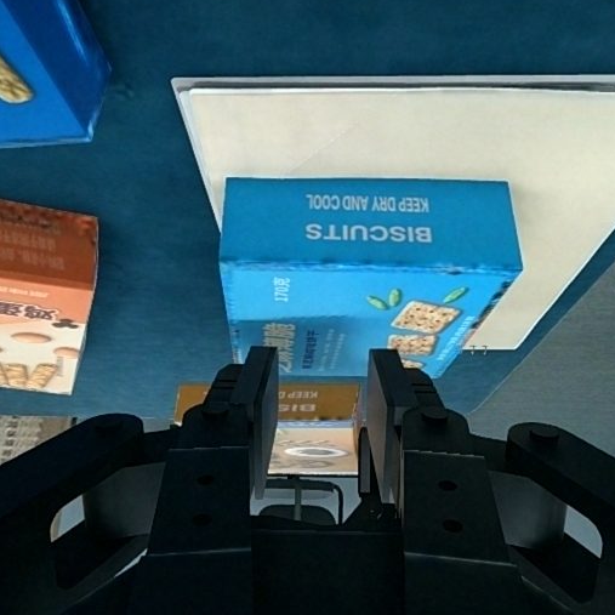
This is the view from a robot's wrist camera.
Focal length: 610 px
[request] Is the camera more than 41 cm away from the light blue cookie box at x=443, y=280? Reply YES or NO.
[reply] NO
[request] Is the camera more than 20 cm away from the cream rectangular slab at x=554, y=141? Reply YES or NO.
[reply] YES
[request] Is the camera more than 23 cm away from pixel x=127, y=548? Reply YES or NO.
[reply] NO
[request] Is the camera more than 40 cm away from pixel x=410, y=24? Reply YES or NO.
[reply] NO
